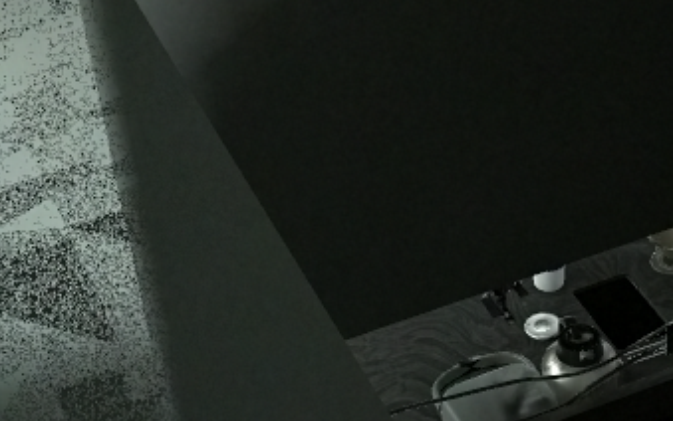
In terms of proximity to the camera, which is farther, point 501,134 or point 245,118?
point 501,134

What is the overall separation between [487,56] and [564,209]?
41.0 centimetres

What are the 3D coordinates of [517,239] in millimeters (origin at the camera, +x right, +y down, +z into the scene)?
(336, 54, 3580)

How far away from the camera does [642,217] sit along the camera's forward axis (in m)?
3.669

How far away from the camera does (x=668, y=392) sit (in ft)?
13.047

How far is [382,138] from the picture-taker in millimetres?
3330

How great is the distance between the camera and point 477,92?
10.996ft

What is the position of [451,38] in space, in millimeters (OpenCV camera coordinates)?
(195, -292, 3267)

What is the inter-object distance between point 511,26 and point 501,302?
104.7 cm

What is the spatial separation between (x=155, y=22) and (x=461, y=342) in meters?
1.473

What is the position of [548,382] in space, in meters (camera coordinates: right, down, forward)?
(0.443, 0.359, 4.019)

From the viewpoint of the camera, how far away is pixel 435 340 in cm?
428.1

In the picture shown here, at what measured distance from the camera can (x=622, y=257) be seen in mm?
4443

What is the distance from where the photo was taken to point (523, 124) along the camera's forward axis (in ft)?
11.254

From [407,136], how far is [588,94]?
353 millimetres

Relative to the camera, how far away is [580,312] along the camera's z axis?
14.123 feet

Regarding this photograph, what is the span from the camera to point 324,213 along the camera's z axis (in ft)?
11.075

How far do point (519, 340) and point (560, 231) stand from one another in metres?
0.689

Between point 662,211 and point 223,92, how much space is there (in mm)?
983
